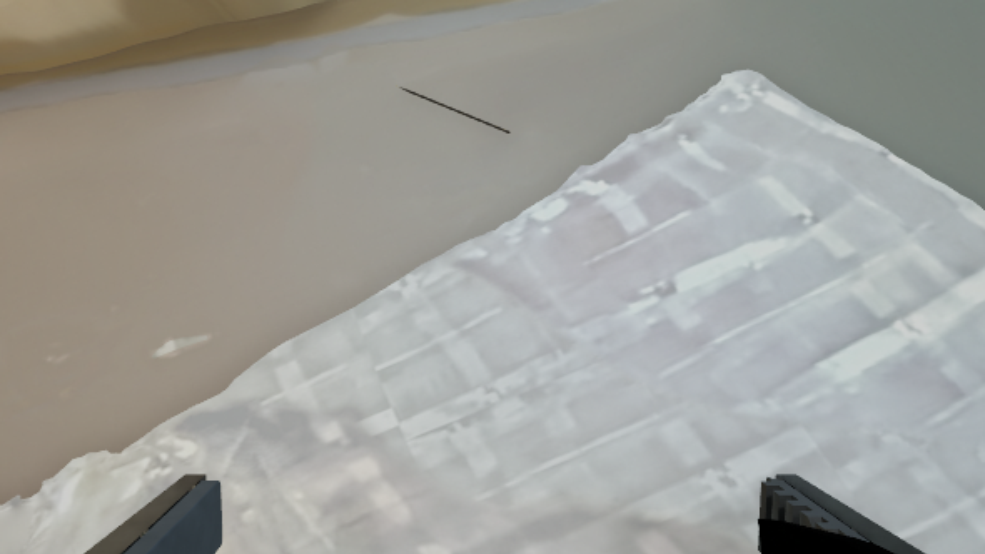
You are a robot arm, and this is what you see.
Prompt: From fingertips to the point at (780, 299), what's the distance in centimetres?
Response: 13.4 centimetres

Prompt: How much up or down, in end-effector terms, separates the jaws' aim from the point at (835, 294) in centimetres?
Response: 3.0 centimetres up

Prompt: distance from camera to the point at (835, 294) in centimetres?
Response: 19.6 centimetres

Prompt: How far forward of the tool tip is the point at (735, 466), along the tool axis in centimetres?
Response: 6.4 centimetres

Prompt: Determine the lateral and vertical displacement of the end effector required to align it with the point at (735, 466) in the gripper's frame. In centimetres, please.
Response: 7.1 centimetres right, then 1.5 centimetres down

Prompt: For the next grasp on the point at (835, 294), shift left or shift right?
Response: right

